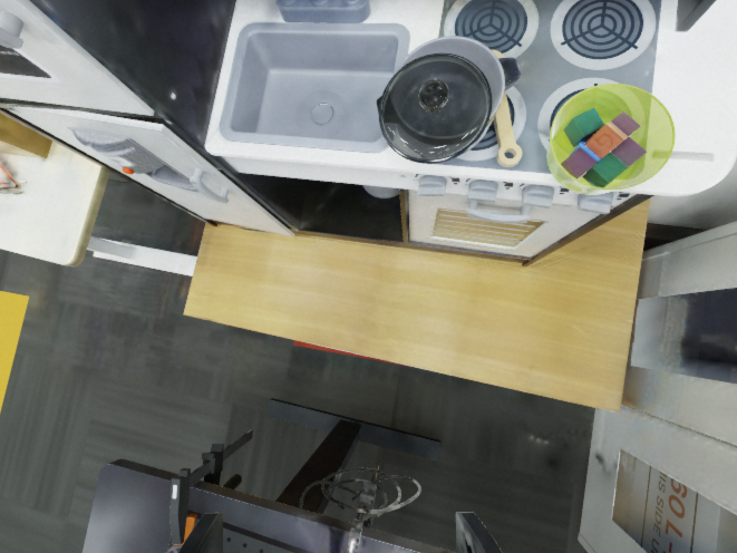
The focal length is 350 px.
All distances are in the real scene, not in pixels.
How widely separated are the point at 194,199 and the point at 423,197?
51.4cm

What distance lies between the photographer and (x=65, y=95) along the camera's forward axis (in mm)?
418

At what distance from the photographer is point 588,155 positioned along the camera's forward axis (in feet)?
1.33

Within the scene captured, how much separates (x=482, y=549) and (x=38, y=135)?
3.411 ft

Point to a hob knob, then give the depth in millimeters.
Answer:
[531,197], 489 millimeters

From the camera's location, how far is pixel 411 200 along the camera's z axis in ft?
2.03

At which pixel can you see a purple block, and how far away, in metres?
(626, 149), 0.403 metres

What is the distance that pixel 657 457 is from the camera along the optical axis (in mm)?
858

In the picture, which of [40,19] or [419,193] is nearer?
[40,19]

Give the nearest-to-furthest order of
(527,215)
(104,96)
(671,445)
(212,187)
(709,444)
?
(104,96) → (527,215) → (212,187) → (709,444) → (671,445)

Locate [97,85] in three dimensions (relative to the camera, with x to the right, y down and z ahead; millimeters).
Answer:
(-302, -211, 380)

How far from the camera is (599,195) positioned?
46.7 cm

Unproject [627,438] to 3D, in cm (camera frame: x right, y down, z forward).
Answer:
(70.6, 44.7, 97.7)

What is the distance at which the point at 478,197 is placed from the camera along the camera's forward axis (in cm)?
50.1

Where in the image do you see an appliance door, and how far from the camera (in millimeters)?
[173,158], 535 millimeters

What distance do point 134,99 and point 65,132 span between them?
9.75 inches

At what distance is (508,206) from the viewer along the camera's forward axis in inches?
22.68

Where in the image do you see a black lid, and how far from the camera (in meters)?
(427, 126), 0.387 meters

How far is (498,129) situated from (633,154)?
0.14m

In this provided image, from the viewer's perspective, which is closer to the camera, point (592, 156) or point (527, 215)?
point (592, 156)

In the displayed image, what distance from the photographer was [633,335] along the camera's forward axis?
1039mm
